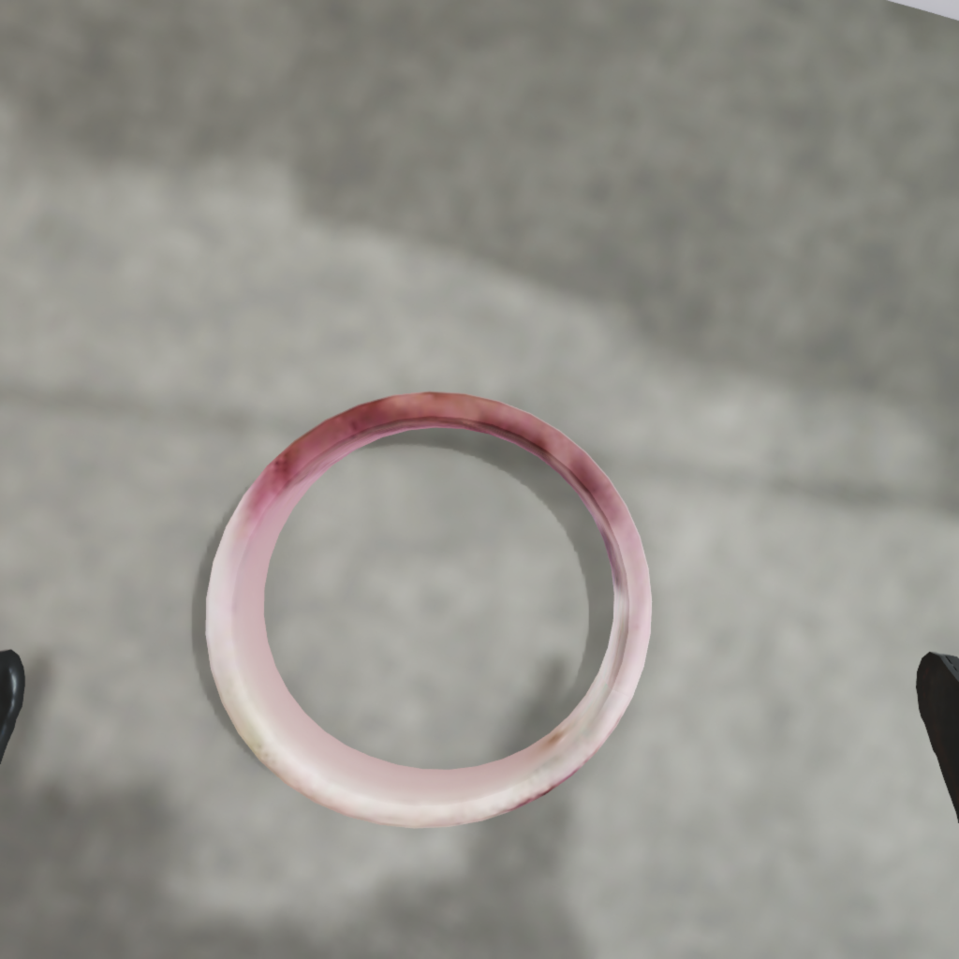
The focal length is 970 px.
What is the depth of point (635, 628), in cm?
18.3
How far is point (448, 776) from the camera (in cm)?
19.4
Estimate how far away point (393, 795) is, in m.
0.18
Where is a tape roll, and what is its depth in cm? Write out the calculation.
Location: (394, 789)
Opposite edges: (206, 610), (651, 610)
Span in the image = 651 − 206 = 445 px
Actual span ≈ 8.1 cm
Distance = focal length × actual span / span in the image = 970 × 8.1 / 445 = 17.7 cm
